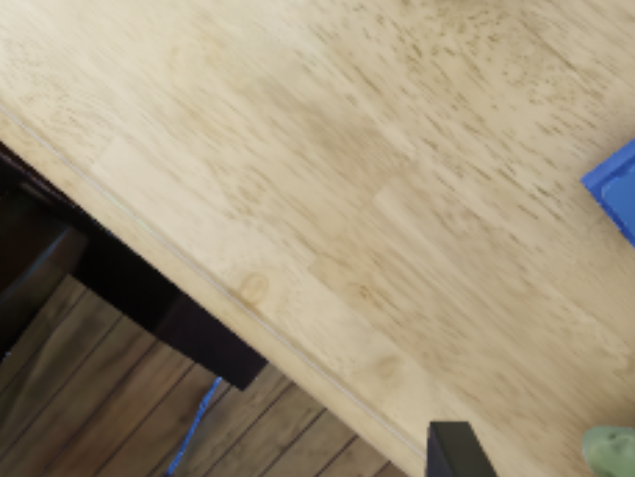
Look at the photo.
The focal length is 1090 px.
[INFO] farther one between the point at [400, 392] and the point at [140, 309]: point at [140, 309]
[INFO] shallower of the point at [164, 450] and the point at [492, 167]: point at [492, 167]
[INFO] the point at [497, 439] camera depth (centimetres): 48.3
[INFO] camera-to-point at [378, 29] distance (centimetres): 44.1
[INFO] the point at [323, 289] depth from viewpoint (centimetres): 46.9
